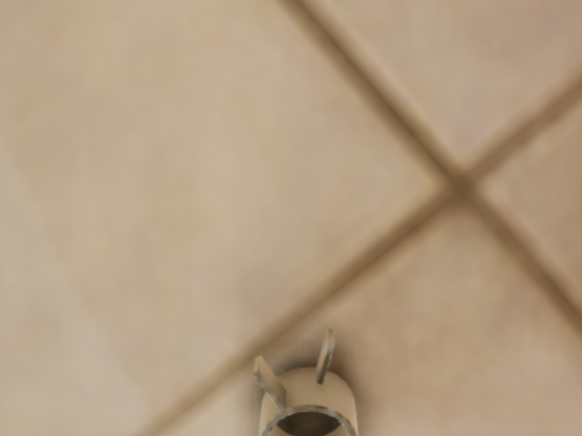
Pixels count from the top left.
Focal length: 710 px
Prompt: quick q: pixel (454, 33) under 60 mm from the cam?
Response: No.

Prompt: depth of pixel (236, 413)
(Unit: mm) Digits only.
Response: 112

Prompt: Which is more close to camera, pixel (564, 64) or pixel (482, 435)?
Response: pixel (564, 64)

Prompt: Distance between pixel (236, 413) and pixel (107, 313) please
(Unit: mm) Digits only.
Response: 25

Prompt: Camera distance of pixel (267, 168) (mm)? Digits only.
Response: 97

Prompt: Depth to pixel (107, 313), please. (Unit: mm) Digits only.
Response: 105

Prompt: How far is pixel (130, 335) from where the picture was taken (mm)? Digits only.
Response: 107

